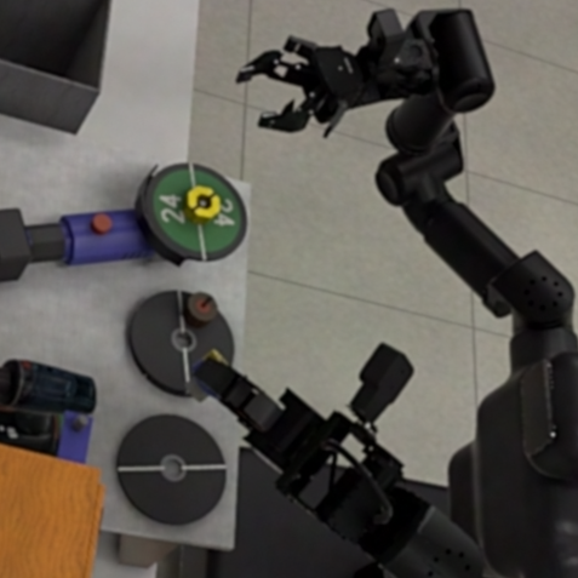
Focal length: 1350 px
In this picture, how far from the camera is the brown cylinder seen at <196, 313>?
Approximately 170 centimeters
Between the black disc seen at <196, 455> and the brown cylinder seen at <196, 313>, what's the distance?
Approximately 18 centimeters
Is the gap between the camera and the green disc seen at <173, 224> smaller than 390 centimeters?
Yes
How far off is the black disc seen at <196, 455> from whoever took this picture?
Approximately 165 centimeters
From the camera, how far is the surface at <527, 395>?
Approximately 170 centimeters
